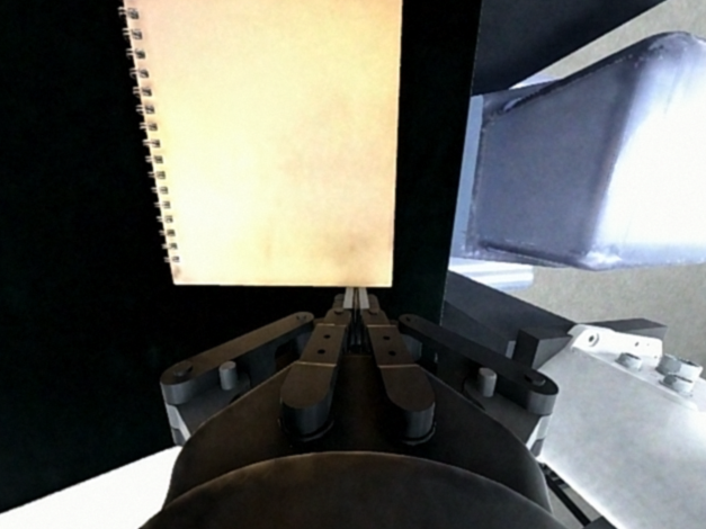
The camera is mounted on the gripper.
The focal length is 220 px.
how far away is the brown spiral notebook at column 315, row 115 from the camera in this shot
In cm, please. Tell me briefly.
12.7cm, roughly.
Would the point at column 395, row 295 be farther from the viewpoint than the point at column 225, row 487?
yes
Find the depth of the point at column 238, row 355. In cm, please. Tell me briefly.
Its depth is about 7.9cm.
